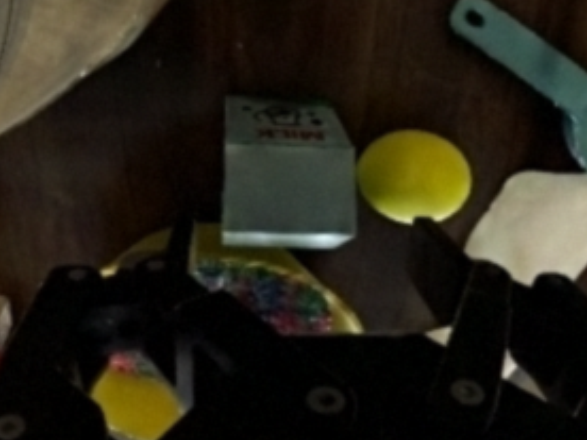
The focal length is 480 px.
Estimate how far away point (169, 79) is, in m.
0.223
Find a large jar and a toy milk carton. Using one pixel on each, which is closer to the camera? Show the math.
Large jar: pixel (20, 58), depth ~ 8.9 cm
Toy milk carton: pixel (275, 145), depth ~ 18.2 cm
Compare the depths: 8.9 < 18.2
Answer: large jar
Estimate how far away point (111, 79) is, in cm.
22.2
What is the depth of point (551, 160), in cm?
24.4
